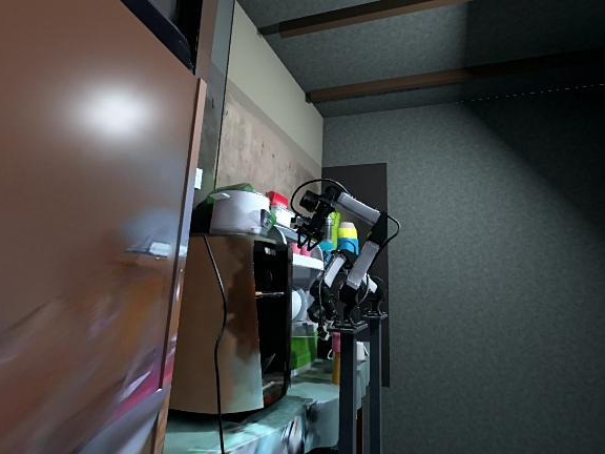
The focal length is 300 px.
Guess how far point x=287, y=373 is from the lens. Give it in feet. around 3.8 feet
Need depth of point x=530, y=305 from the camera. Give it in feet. around 7.0 feet
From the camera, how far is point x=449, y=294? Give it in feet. around 7.6 feet
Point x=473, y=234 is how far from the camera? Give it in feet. around 7.7 feet
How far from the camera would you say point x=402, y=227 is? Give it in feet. around 8.4 feet
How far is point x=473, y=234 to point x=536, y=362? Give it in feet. around 3.3 feet
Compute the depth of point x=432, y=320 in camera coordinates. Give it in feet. around 7.7 feet
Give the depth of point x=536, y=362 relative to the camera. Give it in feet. around 6.8 feet
